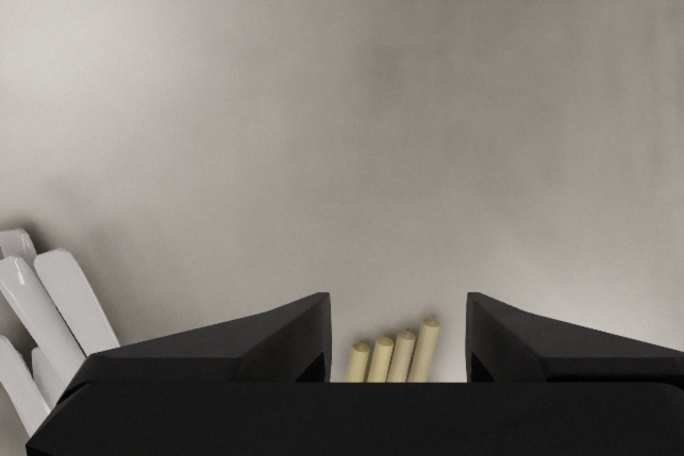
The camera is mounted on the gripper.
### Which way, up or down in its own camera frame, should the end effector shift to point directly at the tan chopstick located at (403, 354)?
down

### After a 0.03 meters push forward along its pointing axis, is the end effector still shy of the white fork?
yep

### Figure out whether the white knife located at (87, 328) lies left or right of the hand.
left

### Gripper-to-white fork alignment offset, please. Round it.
left 0.10 meters and down 0.04 meters

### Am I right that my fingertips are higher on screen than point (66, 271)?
nope

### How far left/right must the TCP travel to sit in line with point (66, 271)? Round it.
left 0.09 meters

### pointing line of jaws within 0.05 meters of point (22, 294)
nope

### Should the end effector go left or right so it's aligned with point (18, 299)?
left

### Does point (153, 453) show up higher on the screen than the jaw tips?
nope

